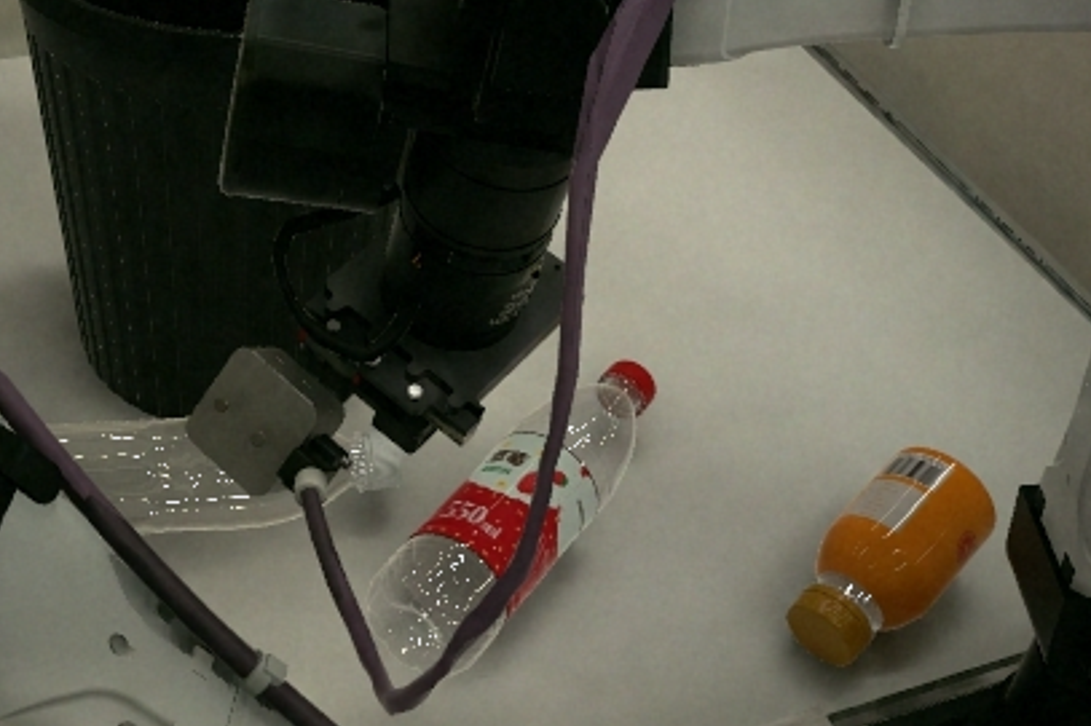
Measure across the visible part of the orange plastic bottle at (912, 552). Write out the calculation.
True size ≈ 6.2 cm
Edges: (854, 501), (949, 584)
Apparent size = √((949 − 854)² + (584 − 501)²) = 126 px
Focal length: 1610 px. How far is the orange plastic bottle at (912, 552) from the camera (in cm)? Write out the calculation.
Distance = focal length × true size ÷ apparent size = 1610 × 6.2 ÷ 126 = 79.2 cm
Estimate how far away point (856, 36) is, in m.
0.506
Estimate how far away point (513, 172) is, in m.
0.525
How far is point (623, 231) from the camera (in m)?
1.087
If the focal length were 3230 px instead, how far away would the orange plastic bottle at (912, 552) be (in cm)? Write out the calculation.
Distance = focal length × true size ÷ apparent size = 3230 × 6.2 ÷ 126 = 158.9 cm
